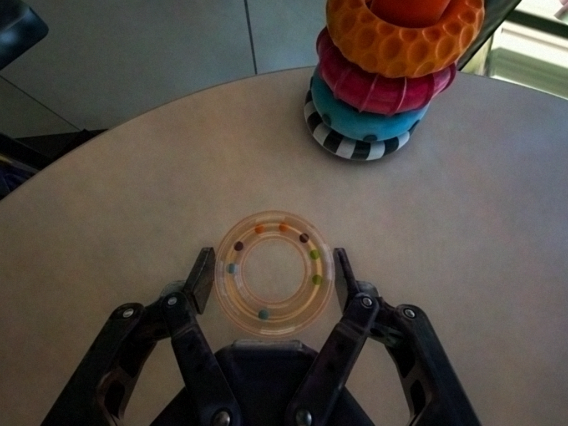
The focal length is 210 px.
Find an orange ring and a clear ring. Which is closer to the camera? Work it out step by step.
Orange ring: pixel (359, 47), depth ≈ 11.6 cm
Clear ring: pixel (274, 221), depth ≈ 14.4 cm
Depths: 11.6 < 14.4
Closer to the camera: orange ring
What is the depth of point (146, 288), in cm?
17.4
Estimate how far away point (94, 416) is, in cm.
7.0
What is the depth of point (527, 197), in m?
0.20
